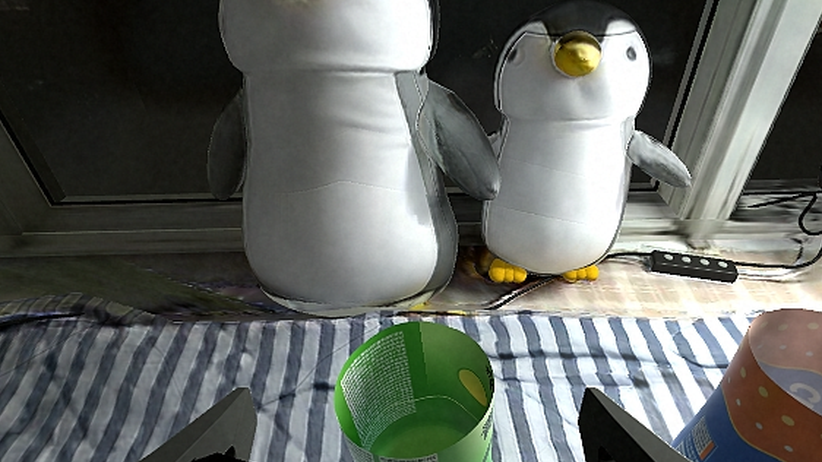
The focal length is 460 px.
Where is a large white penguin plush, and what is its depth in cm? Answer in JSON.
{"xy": [381, 231], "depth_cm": 34.5}
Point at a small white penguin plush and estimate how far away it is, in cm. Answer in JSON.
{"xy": [547, 148], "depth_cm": 34.6}
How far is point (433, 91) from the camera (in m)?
0.32
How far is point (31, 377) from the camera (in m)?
0.32
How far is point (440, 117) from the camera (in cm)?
31.6
